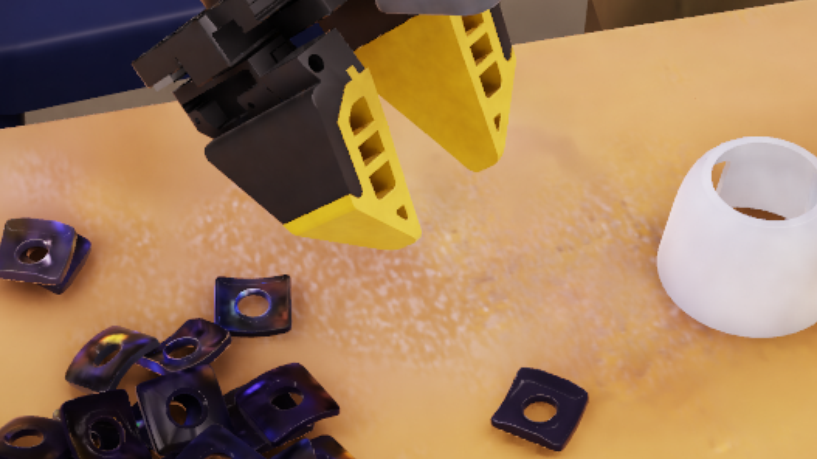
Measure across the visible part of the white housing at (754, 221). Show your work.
True span ≈ 7.4 cm
Edges: (739, 334), (767, 136)
Span in the image = sqrt((767 - 739)^2 + (334 - 136)^2) = 200 px
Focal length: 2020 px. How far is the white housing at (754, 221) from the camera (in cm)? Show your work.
Depth = focal length * true span / span in the image = 2020 * 7.4 / 200 = 74.7 cm
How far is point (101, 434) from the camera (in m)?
0.687
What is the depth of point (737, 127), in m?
0.800
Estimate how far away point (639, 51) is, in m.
0.831
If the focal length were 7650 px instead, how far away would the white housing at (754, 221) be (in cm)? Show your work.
Depth = focal length * true span / span in the image = 7650 * 7.4 / 200 = 283.1 cm
